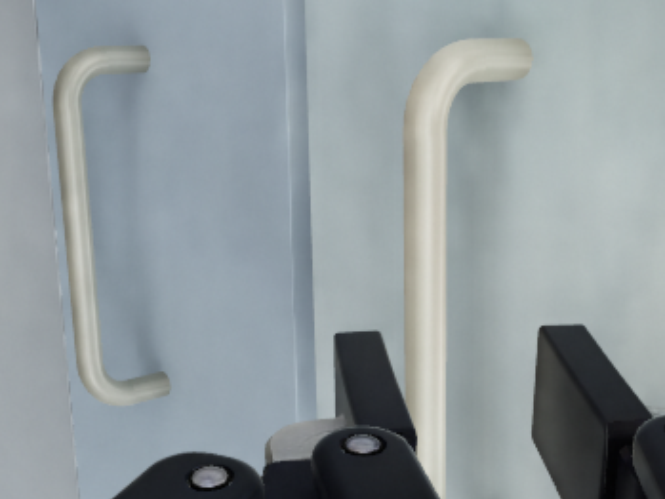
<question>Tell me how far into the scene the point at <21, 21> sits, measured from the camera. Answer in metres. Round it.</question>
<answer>0.38</answer>
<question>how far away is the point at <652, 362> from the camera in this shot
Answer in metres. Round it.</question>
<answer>0.19</answer>
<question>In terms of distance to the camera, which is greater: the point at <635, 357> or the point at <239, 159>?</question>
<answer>point at <239, 159></answer>
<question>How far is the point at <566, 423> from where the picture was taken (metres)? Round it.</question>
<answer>0.15</answer>
